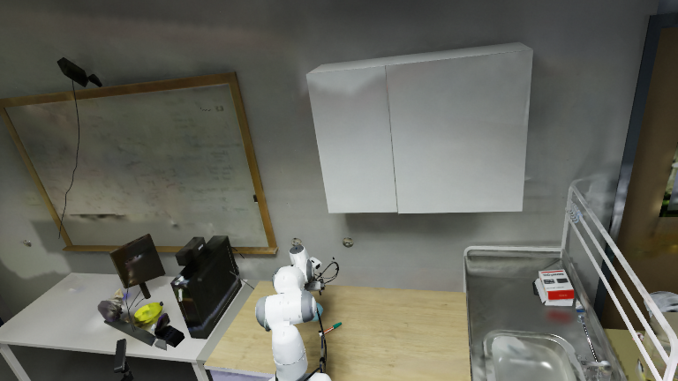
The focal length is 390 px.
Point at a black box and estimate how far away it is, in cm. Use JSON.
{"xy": [205, 295], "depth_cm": 225.5}
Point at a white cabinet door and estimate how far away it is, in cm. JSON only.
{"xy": [448, 146], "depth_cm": 184.6}
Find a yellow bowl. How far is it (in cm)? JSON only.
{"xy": [142, 314], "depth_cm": 249.6}
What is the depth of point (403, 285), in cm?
264.6
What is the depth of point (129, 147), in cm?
261.7
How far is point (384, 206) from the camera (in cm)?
206.1
